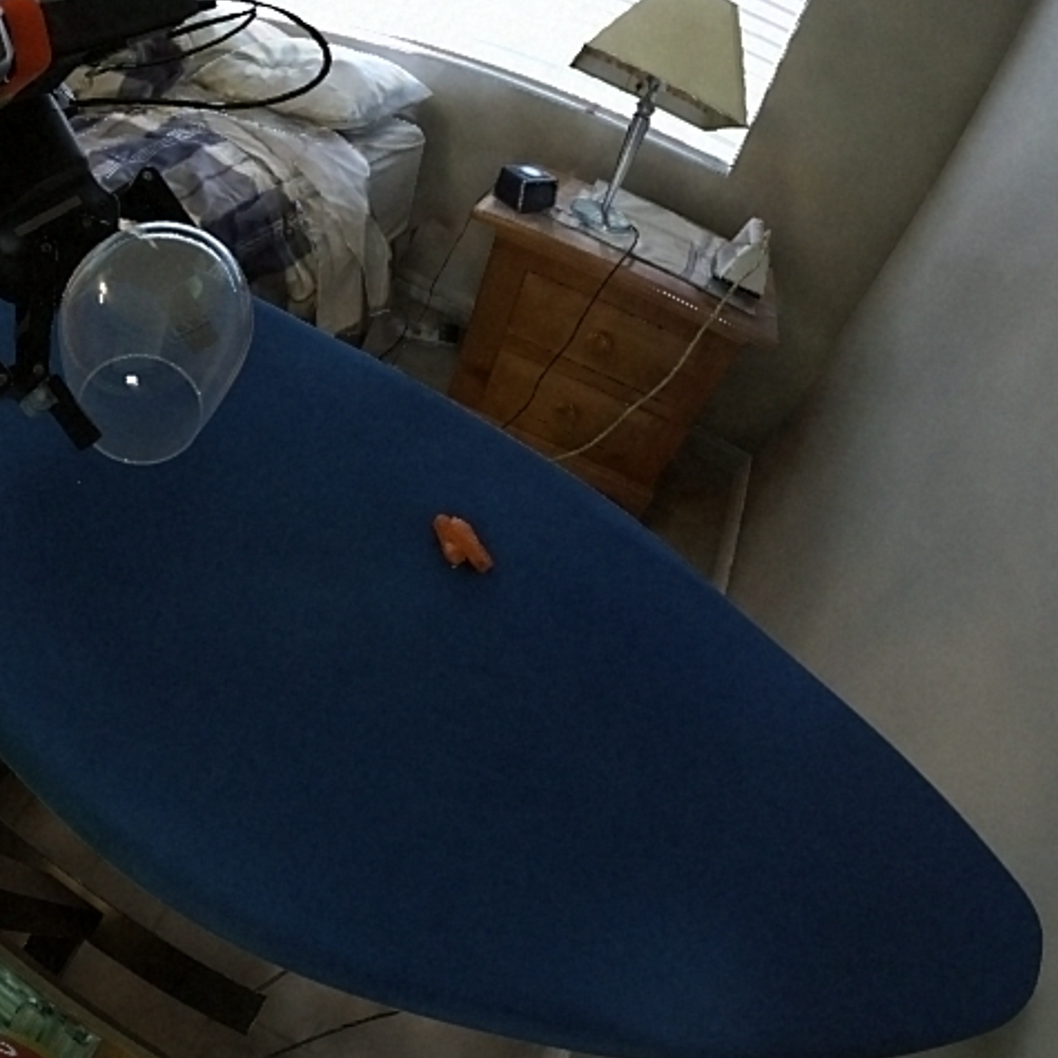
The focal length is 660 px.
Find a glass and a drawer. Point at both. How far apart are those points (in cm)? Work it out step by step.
Glass: at (136, 306), depth ≈ 22.5 cm
Drawer: at (511, 384), depth ≈ 149.3 cm
Difference across the image ≈ 27.3 cm
Depth difference = 149.3 - 22.5 = 126.8 cm
Distance = √(difference across the image² + depth difference²) = √(27.3² + 126.8²) = 129.7 cm
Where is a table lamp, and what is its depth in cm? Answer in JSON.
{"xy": [640, 47], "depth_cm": 87.1}
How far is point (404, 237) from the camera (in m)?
1.569
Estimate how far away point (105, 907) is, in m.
0.725
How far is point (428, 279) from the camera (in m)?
1.937
